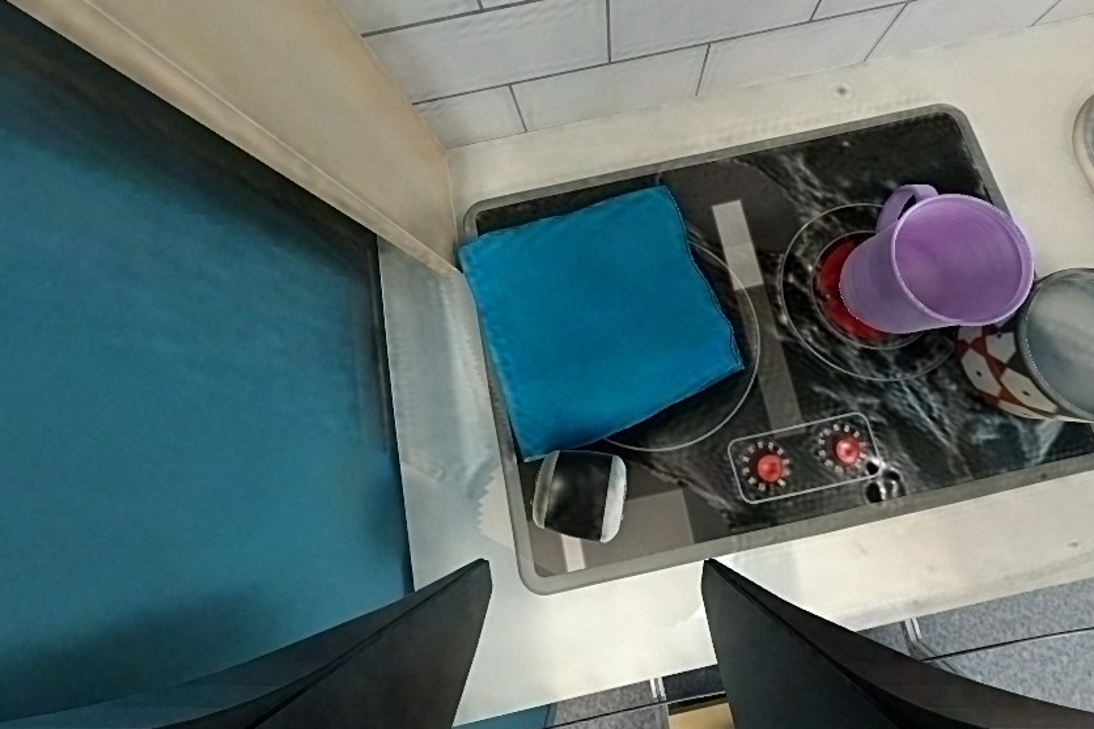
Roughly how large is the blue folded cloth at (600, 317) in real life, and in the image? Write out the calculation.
Physical size ≈ 10.9 cm
Edges: (489, 354), (707, 283)
Apparent size = √((707 - 489)² + (354 - 283)²) = 229 px
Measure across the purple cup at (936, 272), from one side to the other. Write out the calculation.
Physical size ≈ 5.1 cm
Edges: (936, 194), (936, 328)
Apparent size = 328 - 194 = 134 px
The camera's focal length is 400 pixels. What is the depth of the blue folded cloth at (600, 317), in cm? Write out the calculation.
Distance from the camera = focal length · physical size / apparent size = 400 · 10.9 / 229 = 19.0 cm
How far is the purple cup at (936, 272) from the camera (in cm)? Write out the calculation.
Distance from the camera = focal length · physical size / apparent size = 400 · 5.1 / 134 = 15.2 cm
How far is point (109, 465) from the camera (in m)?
0.09
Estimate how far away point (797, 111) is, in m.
0.22
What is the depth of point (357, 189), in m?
0.13
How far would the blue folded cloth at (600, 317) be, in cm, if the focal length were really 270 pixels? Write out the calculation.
Distance from the camera = focal length · physical size / apparent size = 270 · 10.9 / 229 = 12.9 cm
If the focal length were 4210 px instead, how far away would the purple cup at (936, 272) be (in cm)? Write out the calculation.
Distance from the camera = focal length · physical size / apparent size = 4210 · 5.1 / 134 = 160.2 cm
